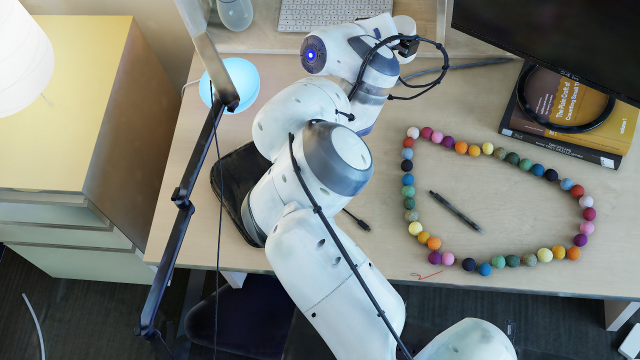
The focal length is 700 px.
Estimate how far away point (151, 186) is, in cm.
204.3
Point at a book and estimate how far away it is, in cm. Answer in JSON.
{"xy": [580, 152], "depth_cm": 144.9}
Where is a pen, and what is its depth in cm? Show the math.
Pixel: (441, 201)
Edge pixels: (430, 190), (483, 233)
Size in pixels = √((483 − 430)² + (233 − 190)²) = 68 px
True size ≈ 14.3 cm
Depth = focal length × true size / size in pixels = 700 × 14.3 / 68 = 147.2 cm
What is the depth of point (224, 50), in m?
1.721
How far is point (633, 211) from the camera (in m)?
1.407
